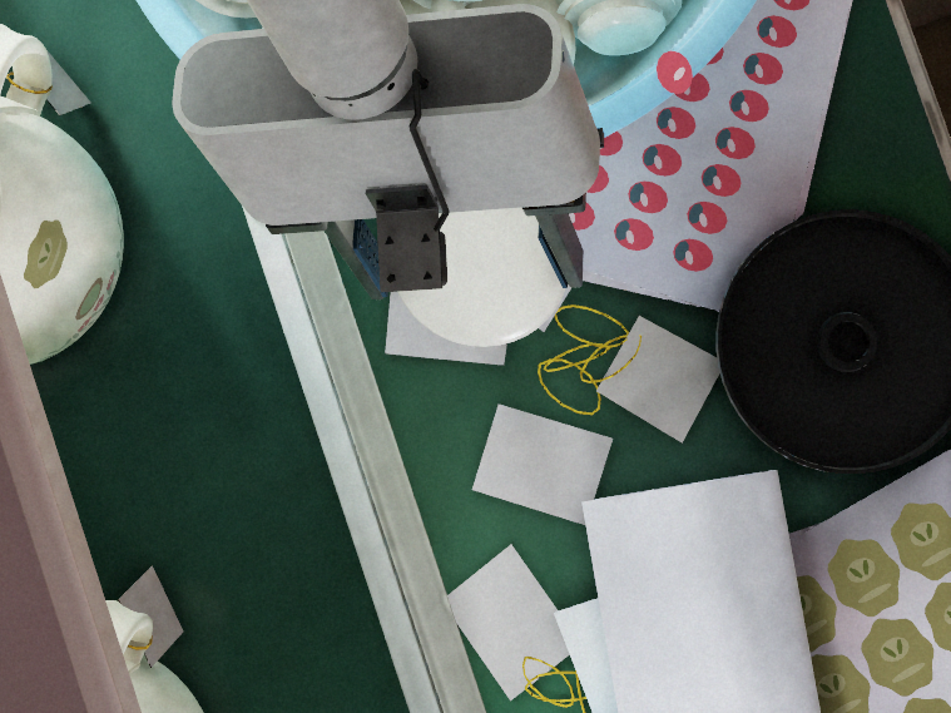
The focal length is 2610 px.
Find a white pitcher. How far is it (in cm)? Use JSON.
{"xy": [70, 261], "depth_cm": 131.8}
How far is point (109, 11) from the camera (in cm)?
145.2
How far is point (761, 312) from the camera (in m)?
1.392
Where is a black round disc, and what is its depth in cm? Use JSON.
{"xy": [831, 320], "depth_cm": 138.5}
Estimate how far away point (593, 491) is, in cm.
140.6
